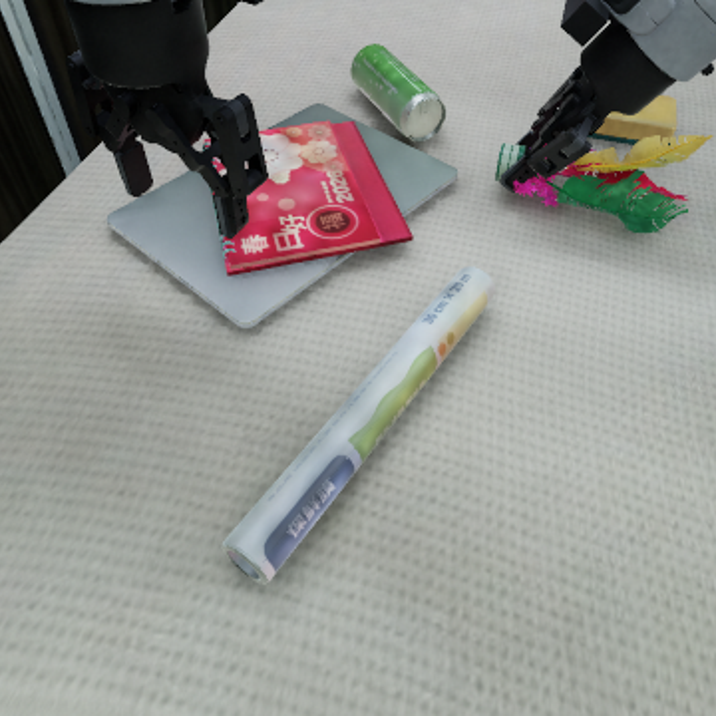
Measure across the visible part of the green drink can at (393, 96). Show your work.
True span ≈ 5.4 cm
Edge pixels: (380, 110), (415, 74)
Apparent span = sqrt((415 - 380)^2 + (110 - 74)^2) = 50 px
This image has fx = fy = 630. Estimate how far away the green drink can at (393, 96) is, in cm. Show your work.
Distance = focal length * true span / apparent span = 630 * 5.4 / 50 = 68.0 cm
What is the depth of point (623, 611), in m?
0.39
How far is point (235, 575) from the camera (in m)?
0.41
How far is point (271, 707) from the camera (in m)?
0.36
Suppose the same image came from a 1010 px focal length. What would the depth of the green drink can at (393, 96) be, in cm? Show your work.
Distance = focal length * true span / apparent span = 1010 * 5.4 / 50 = 109.1 cm
